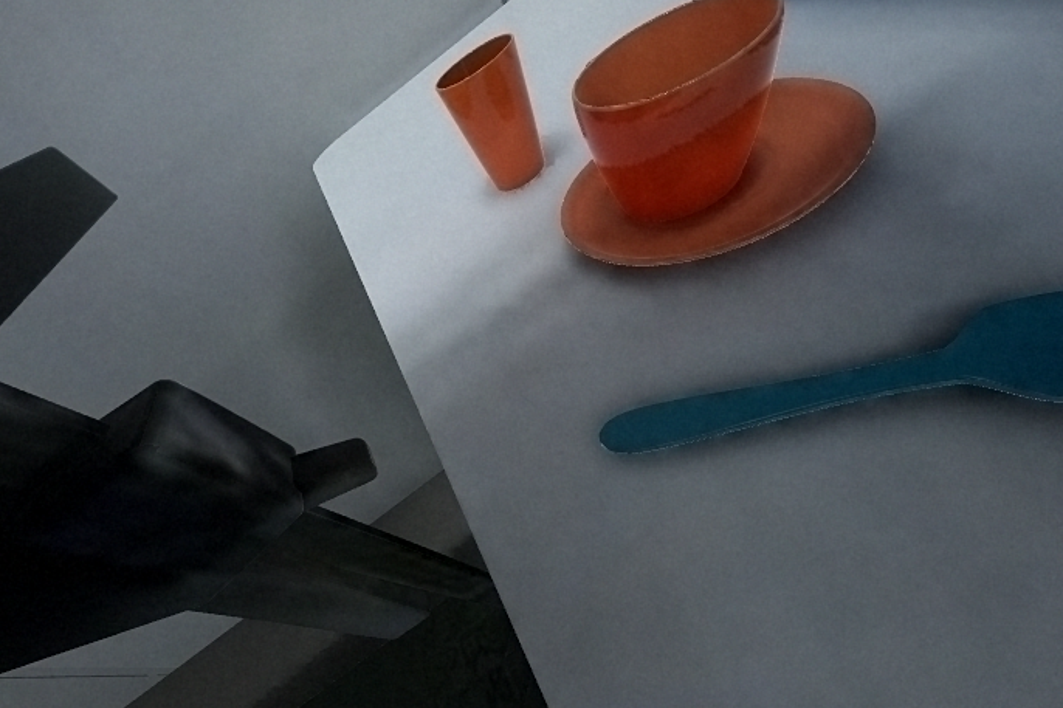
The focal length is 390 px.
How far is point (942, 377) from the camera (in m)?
0.076
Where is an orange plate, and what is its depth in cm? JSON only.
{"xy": [780, 178], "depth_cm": 12.5}
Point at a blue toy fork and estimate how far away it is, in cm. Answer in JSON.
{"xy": [1026, 354], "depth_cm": 7.2}
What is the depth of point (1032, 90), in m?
0.108
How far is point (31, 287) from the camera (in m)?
0.114
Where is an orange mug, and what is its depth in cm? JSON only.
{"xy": [632, 116], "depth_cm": 10.7}
